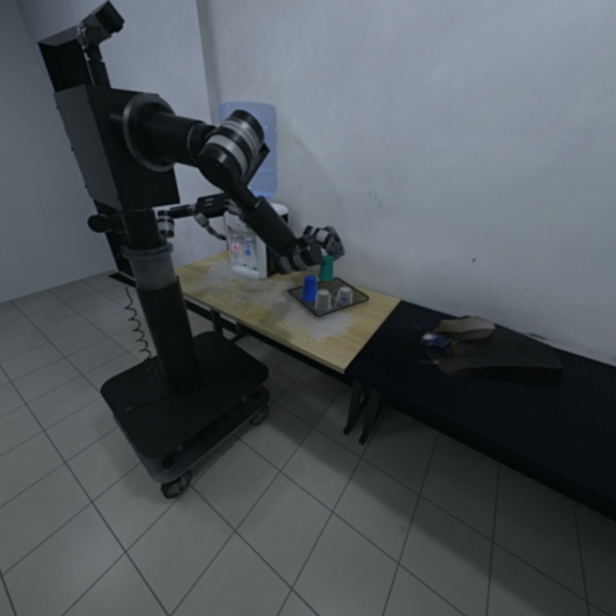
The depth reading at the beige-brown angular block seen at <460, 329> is 1003 mm.
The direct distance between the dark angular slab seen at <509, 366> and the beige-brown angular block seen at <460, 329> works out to 182 mm.
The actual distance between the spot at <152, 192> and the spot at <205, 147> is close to 297 mm.
